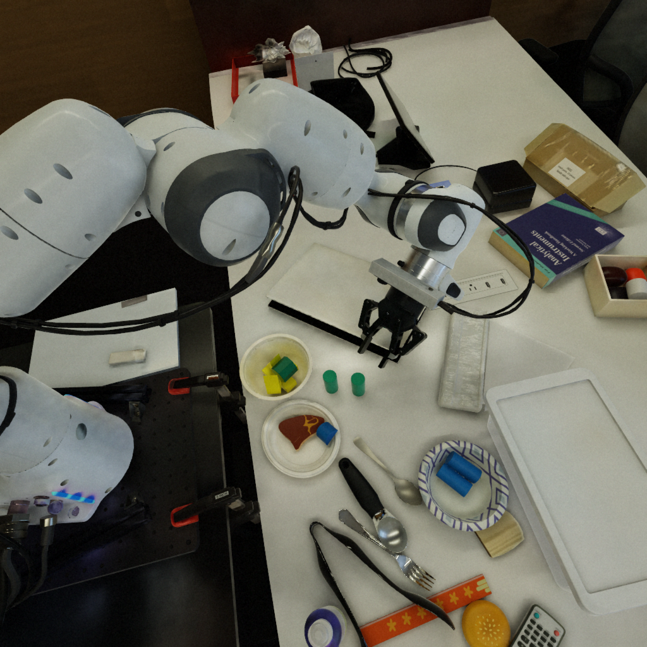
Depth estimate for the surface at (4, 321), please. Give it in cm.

38.0 cm

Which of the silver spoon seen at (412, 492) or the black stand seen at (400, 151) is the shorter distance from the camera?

the silver spoon

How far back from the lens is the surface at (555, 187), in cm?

110.4 cm

